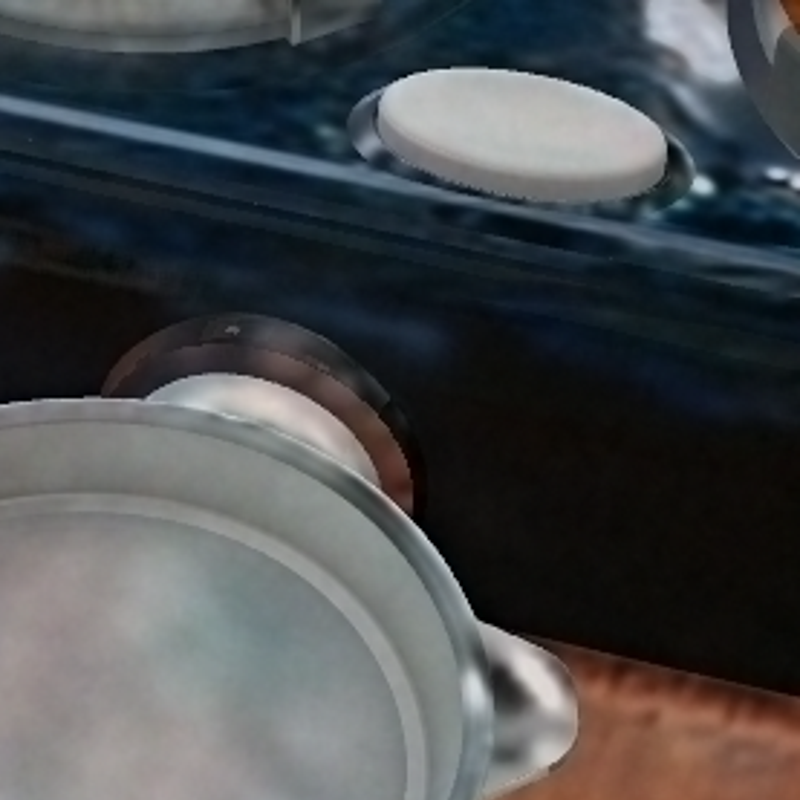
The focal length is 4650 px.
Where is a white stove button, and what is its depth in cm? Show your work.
Location: (440, 119)
Edge pixels: (379, 106), (663, 163)
Span in the image = √((663 - 379)² + (163 - 106)²) = 290 px
True span ≈ 3.0 cm
Depth = focal length · true span / span in the image = 4650 · 3.0 / 290 = 48.1 cm
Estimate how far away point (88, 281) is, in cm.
47.8
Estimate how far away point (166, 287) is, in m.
0.475
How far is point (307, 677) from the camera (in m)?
0.375
